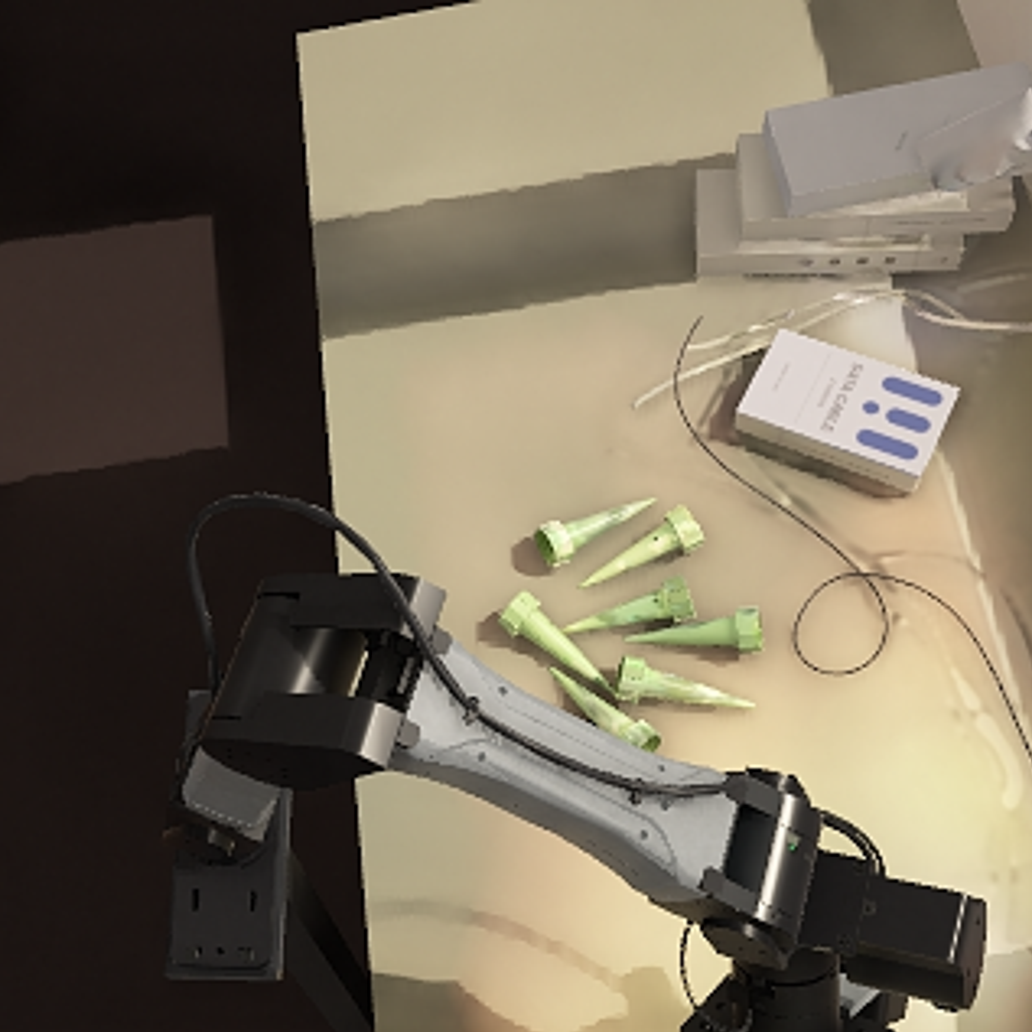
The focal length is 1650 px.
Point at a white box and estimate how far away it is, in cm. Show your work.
Location: (877, 424)
Edges: (755, 376), (937, 441)
Apparent span = sqrt((937 - 755)^2 + (441 - 376)^2) = 193 px
True span ≈ 13.9 cm
Depth = focal length * true span / apparent span = 1650 * 13.9 / 193 = 118.8 cm
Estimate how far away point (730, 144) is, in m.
1.391
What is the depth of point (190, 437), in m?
2.221
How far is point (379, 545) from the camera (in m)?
1.277
